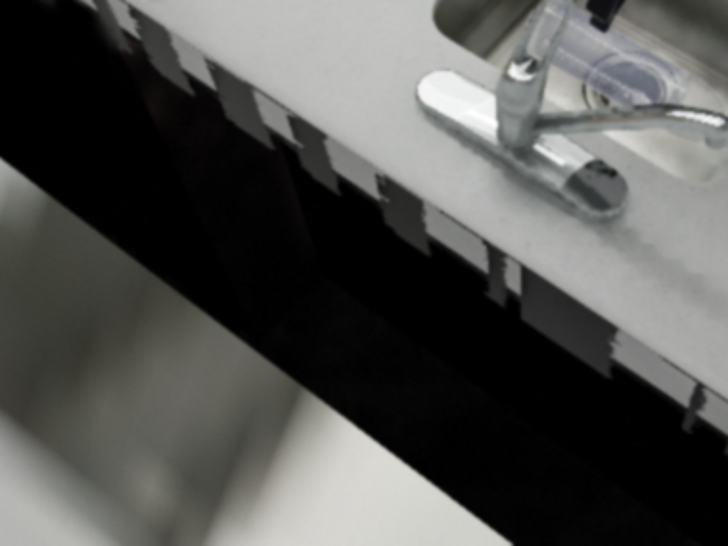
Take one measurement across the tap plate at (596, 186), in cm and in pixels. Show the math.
Real size ~ 25.6 cm
Edge pixels: (421, 77), (624, 206)
Apparent size = sqrt((624 - 421)**2 + (206 - 77)**2) = 241 px
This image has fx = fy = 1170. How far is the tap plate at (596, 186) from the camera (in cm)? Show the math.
Distance from the camera = focal length * real size / apparent size = 1170 * 25.6 / 241 = 124.3 cm
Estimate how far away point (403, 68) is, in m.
1.244
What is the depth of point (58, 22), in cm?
139.4
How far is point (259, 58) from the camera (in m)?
1.249
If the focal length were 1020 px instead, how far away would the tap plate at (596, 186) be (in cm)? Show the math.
Distance from the camera = focal length * real size / apparent size = 1020 * 25.6 / 241 = 108.3 cm
